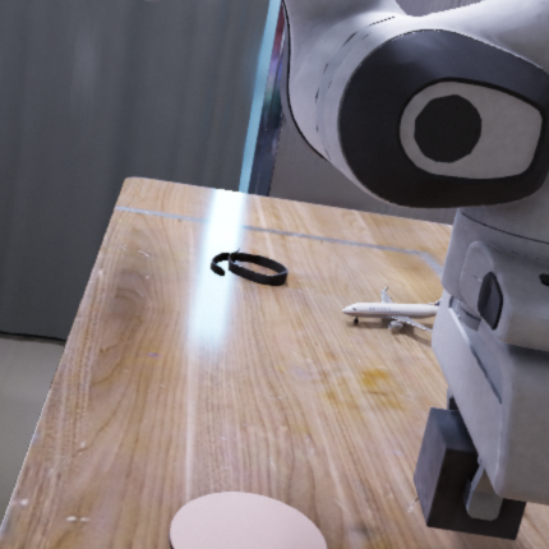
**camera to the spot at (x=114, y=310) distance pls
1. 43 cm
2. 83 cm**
2

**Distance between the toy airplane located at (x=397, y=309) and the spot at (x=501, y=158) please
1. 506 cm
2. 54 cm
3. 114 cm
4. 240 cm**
2

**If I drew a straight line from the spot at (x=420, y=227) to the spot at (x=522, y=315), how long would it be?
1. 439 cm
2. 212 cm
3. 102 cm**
3

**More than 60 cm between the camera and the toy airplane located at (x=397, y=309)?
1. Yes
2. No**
1

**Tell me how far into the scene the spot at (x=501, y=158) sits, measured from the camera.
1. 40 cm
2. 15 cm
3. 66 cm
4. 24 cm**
1

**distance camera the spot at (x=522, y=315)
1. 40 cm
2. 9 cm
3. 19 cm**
1

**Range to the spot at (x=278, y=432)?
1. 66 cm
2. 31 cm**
1

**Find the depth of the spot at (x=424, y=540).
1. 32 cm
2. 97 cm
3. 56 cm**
3

